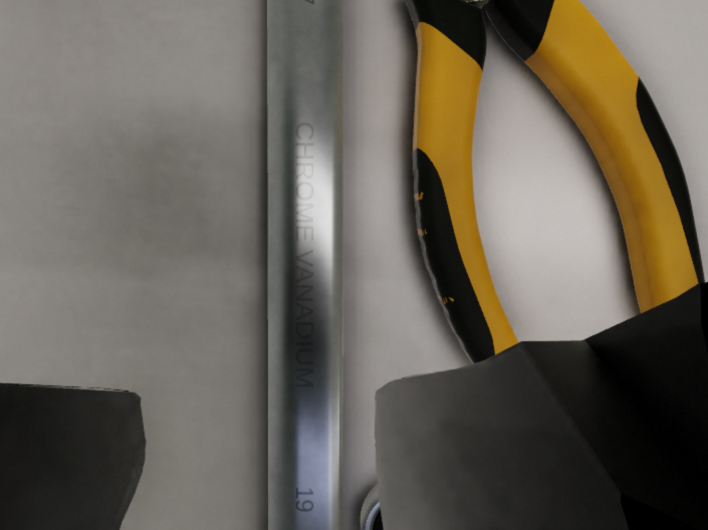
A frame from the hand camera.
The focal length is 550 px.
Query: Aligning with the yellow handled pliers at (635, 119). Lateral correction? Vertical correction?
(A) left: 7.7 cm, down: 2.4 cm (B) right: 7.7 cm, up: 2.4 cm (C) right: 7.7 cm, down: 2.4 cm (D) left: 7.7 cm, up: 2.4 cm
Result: B
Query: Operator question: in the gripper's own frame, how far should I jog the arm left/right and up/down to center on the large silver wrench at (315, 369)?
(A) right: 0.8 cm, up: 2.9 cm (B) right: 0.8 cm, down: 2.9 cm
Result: B
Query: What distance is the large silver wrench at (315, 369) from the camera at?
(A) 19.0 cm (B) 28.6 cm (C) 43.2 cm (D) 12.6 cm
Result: D
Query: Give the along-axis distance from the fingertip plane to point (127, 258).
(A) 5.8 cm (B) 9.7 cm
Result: A
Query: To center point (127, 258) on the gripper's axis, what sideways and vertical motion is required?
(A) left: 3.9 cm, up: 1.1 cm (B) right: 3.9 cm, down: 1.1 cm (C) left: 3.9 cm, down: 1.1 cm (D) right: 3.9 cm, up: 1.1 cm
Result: C
